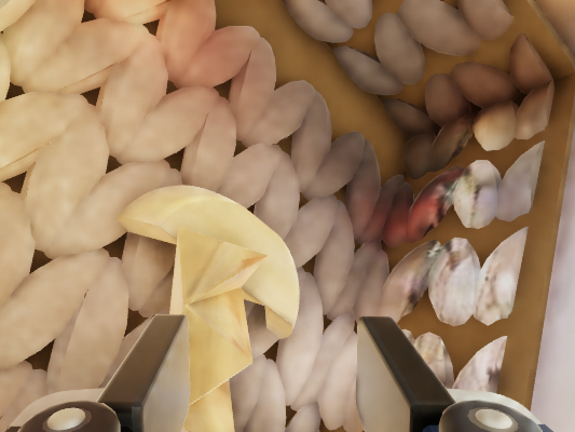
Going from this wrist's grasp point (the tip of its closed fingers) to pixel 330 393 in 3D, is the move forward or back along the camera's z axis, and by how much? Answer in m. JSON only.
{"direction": "forward", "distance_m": 0.069}

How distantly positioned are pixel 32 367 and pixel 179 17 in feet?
0.418

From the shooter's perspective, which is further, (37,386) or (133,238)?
(133,238)

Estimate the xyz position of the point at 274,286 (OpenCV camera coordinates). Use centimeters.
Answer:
(-0.4, 2.3, 15.2)

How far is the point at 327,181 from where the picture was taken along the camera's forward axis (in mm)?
201

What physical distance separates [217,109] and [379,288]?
95 mm

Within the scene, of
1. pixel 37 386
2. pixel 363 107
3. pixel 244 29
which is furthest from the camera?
pixel 363 107

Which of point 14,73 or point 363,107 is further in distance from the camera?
point 363,107

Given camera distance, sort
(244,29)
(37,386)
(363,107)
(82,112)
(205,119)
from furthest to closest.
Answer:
(363,107) → (244,29) → (205,119) → (82,112) → (37,386)

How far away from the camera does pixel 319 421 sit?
0.174m

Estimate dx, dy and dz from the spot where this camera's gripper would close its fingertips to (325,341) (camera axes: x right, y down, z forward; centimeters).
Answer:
(1.8, 1.7, 7.9)

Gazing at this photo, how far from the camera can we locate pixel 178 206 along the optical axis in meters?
0.139

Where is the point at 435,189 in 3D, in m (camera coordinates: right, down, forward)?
(0.063, -0.011, 0.201)

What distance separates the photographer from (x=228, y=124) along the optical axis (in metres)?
0.176

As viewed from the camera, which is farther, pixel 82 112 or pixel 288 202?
pixel 288 202

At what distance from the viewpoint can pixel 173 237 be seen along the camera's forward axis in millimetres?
135

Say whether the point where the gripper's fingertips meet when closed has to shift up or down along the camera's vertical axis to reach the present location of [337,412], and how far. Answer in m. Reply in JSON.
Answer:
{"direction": "down", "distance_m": 0.039}

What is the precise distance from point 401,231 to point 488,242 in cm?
4.3

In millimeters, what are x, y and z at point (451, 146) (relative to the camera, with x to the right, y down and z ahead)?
(74, -32, 216)

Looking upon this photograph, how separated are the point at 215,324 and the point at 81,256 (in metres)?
0.048

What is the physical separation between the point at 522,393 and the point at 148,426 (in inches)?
4.06

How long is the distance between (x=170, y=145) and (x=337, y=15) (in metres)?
0.100

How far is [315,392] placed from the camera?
0.578ft

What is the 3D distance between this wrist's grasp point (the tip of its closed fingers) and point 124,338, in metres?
0.060

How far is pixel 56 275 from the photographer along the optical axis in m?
0.131

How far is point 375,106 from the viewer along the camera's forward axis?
0.773ft

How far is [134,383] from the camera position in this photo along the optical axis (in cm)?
6.9
